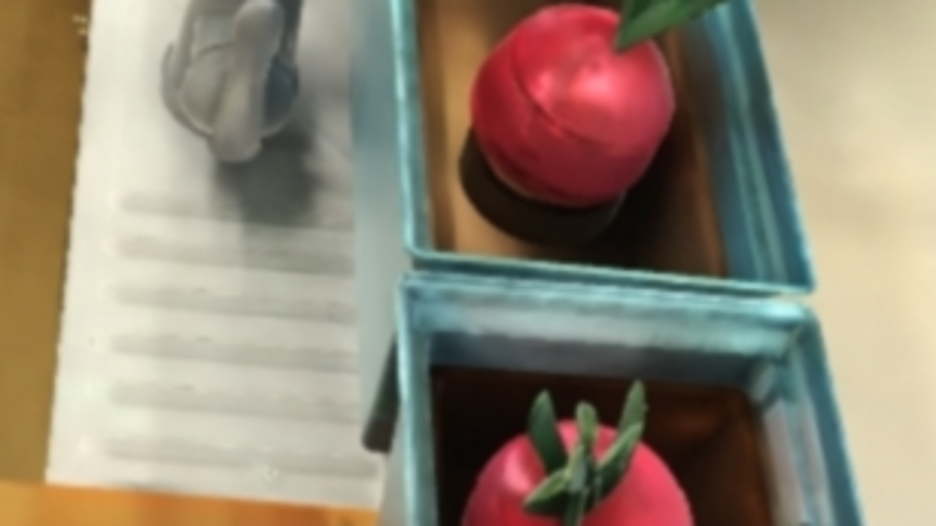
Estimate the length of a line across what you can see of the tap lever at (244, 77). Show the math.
Actual size ≈ 3.3 cm
Opposite edges: (212, 49), (288, 116)
Size in pixels = sqrt((288 - 212)^2 + (116 - 49)^2) = 101 px
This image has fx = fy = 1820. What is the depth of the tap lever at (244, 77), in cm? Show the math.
Depth = focal length * actual size / size in pixels = 1820 * 3.3 / 101 = 59.5 cm
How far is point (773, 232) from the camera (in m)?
0.45
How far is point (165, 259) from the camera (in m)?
0.60
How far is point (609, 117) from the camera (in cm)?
46.3
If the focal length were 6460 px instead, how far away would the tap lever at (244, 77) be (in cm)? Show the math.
Depth = focal length * actual size / size in pixels = 6460 * 3.3 / 101 = 211.1 cm
